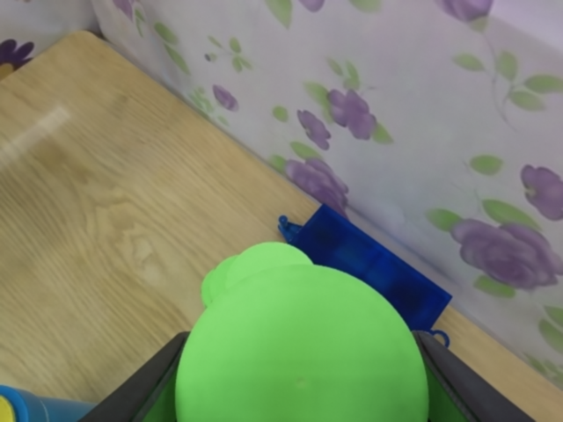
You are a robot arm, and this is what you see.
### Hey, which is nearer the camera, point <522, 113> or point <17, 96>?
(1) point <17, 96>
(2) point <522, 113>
(2)

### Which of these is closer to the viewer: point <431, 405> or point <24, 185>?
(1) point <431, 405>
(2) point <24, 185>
(1)

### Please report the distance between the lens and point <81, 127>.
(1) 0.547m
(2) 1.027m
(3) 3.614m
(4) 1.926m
(1)

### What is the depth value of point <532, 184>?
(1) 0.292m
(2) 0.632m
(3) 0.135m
(1)

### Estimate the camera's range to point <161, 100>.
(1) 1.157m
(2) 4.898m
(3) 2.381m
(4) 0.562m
(4)

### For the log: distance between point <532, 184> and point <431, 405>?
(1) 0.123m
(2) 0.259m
(2)

